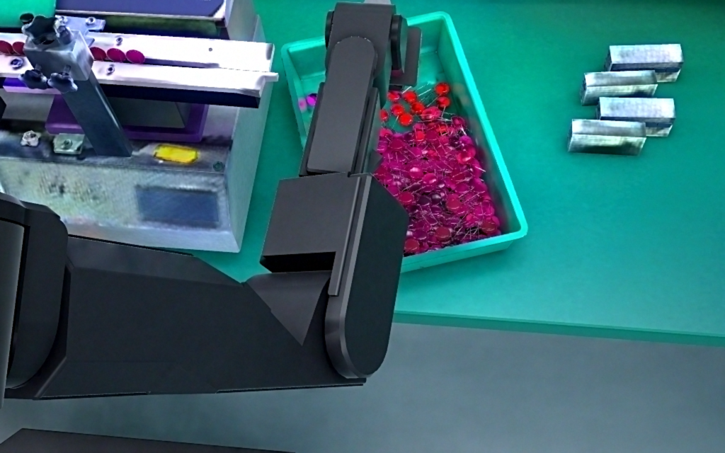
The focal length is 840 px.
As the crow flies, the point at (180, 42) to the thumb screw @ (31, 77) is 16 centimetres.
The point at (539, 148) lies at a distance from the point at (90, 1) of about 59 centimetres.
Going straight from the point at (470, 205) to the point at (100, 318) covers 67 centimetres.
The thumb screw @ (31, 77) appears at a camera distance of 80 centimetres.
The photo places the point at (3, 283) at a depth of 40 centimetres.
